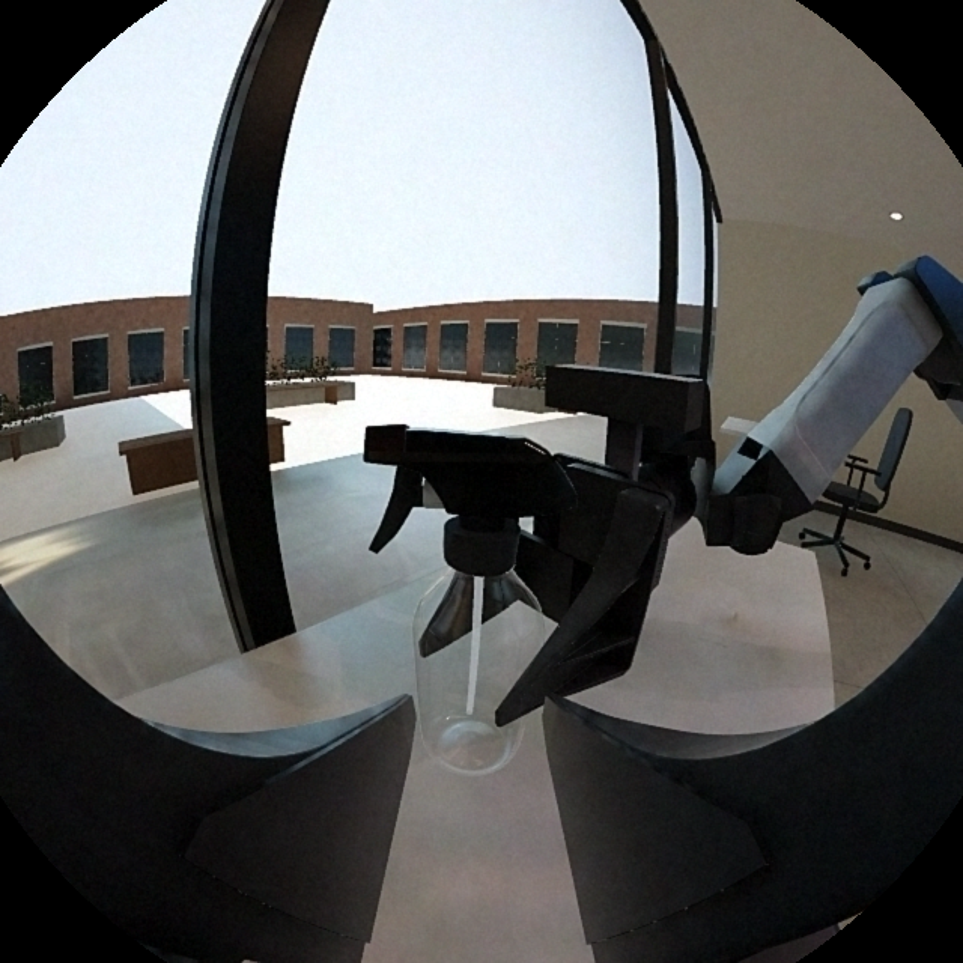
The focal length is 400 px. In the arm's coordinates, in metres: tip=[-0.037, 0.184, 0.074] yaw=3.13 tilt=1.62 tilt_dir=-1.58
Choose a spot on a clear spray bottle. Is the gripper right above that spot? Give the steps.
Clear spray bottle: at (467, 640)
Going straight down, the gripper lands at: (466, 848)
Gap right in the image ≈ -0.005 m
Gap up in the image ≈ 0.046 m
Image right, in the arm's axes = (cos(yaw), sin(yaw)) = (cos(3.13), sin(3.13)) = (-1.000, 0.012)
Image up, in the arm's axes = (-sin(yaw), cos(yaw)) = (-0.012, -1.000)
Move = gap right * image right + gap up * image up = -0.005 * (-1.000, 0.012) + 0.046 * (-0.012, -1.000) = (0.004, -0.046) m
New position = tip + move = (-0.037, 0.184) + (0.004, -0.046) = (-0.033, 0.138) m
Distance to move = sqrt(0.004^2 + (-0.046)^2) = 0.046 m
Lined up (within 0.02 m)? 0.046 >= 0.02, so no
